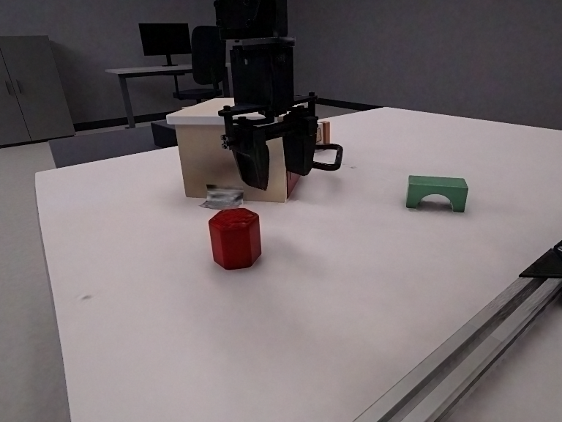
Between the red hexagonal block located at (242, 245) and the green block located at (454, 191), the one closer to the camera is the red hexagonal block.
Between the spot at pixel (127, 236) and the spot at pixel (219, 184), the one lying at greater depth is the spot at pixel (219, 184).
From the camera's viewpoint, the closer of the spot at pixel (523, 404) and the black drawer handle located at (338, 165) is the spot at pixel (523, 404).
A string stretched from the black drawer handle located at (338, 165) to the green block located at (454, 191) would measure 13.0 cm.
